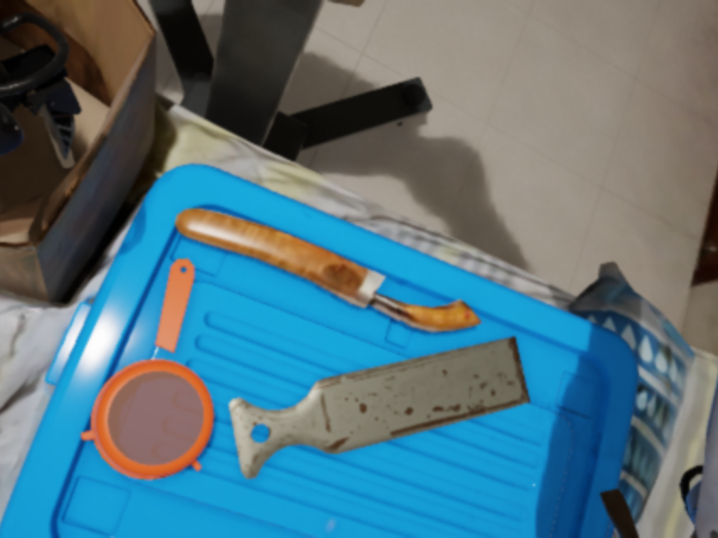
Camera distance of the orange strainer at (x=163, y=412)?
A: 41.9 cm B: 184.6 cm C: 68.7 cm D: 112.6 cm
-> C
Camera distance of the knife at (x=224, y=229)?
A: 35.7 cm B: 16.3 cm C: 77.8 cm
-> C
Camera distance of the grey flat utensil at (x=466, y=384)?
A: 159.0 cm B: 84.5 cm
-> B
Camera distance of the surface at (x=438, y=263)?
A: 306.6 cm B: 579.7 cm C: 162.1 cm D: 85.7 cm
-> D
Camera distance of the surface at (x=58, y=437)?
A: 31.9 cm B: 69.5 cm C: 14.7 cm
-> B
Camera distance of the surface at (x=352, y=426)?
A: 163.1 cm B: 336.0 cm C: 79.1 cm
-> C
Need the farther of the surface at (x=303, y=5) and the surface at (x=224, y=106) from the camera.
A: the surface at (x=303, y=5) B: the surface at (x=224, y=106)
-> B
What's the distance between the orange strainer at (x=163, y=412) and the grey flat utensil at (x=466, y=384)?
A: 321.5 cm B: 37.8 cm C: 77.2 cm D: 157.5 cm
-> B
